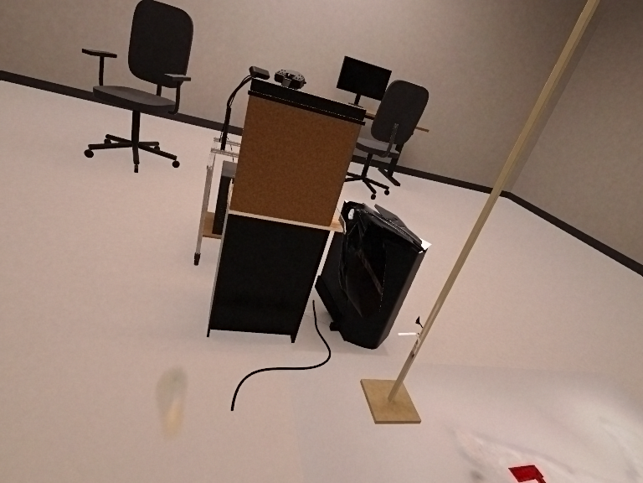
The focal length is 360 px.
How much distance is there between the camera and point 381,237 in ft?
4.411

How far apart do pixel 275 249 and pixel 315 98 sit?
50.9 centimetres

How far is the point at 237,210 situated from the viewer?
1.155 m

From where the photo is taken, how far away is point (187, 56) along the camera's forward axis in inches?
105.95

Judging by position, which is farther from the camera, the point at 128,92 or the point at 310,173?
the point at 128,92

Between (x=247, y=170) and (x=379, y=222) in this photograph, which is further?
(x=379, y=222)

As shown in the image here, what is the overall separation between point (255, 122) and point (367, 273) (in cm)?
69.2

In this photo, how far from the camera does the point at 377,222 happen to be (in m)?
1.337

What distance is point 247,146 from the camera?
1.067m

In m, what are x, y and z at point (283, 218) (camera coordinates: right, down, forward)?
(-0.127, -0.077, 1.196)

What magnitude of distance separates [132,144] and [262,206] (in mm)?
2104

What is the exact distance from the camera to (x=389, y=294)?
1.446 meters

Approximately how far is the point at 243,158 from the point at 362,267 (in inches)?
24.89

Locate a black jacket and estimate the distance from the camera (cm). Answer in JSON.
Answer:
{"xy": [360, 236], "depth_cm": 145.0}

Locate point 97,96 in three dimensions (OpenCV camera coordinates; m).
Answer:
(-1.526, -0.990, 2.442)

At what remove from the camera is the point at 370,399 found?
129.7cm

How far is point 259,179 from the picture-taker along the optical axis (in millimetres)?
1120

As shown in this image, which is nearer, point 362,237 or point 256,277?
point 256,277
